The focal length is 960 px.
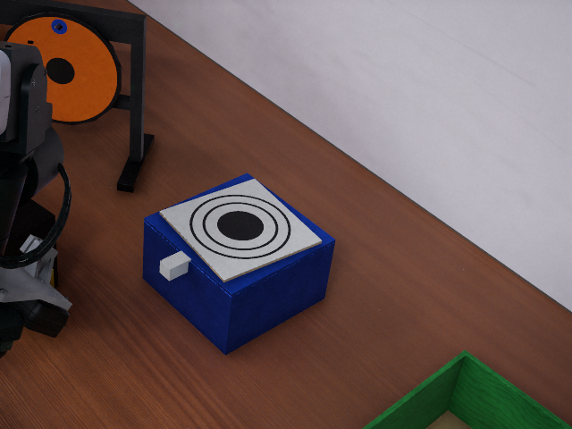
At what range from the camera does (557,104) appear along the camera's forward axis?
0.985 metres

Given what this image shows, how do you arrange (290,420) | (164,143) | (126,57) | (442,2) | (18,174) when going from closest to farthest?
(18,174), (290,420), (442,2), (164,143), (126,57)

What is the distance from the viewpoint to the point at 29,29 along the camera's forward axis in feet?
3.508

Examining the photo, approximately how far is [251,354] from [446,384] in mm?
200

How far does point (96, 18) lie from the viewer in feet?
3.495

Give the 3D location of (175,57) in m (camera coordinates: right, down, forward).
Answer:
(-0.162, -0.231, 1.413)

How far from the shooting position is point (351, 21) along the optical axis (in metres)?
1.169

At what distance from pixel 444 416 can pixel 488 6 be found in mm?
425

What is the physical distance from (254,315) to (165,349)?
9.4 cm

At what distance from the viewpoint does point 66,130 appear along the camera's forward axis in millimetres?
1235

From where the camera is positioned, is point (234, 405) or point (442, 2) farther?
point (442, 2)

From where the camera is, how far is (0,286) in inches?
26.98

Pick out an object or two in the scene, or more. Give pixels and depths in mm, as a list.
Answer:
- blue box [185, 275]: 961 mm
- white square slab [235, 223]: 984 mm

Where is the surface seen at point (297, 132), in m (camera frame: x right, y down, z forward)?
(0.015, -0.110, 1.292)

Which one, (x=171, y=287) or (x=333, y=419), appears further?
(x=171, y=287)

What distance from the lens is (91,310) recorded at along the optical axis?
3.241 feet

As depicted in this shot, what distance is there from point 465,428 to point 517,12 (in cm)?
42.2

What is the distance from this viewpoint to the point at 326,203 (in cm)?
117.6
